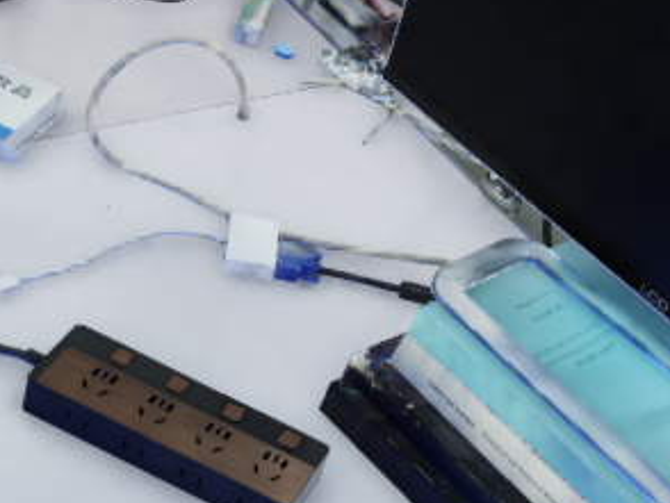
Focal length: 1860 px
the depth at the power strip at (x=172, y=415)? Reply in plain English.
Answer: Depth: 3.9 ft.
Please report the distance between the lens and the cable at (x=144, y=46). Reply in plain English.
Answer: Maybe 4.7 ft.
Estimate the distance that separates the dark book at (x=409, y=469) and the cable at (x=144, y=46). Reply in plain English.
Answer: They're about 1.3 ft apart.
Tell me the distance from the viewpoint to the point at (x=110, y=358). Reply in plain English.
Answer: 4.0 ft.
